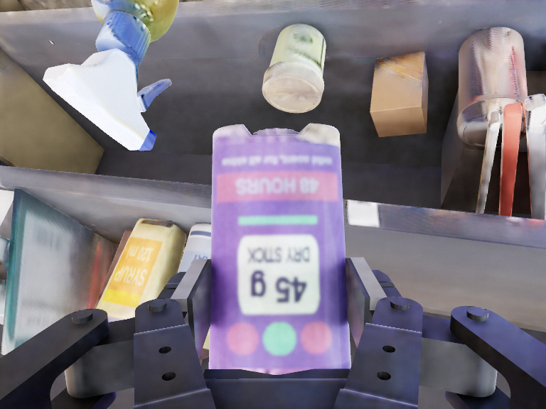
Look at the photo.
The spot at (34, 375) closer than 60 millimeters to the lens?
nope
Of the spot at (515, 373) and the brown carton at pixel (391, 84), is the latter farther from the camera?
yep
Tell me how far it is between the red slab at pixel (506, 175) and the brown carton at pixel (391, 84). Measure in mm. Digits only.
124
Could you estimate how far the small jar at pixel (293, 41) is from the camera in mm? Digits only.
338
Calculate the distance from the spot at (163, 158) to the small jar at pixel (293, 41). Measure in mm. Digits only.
346
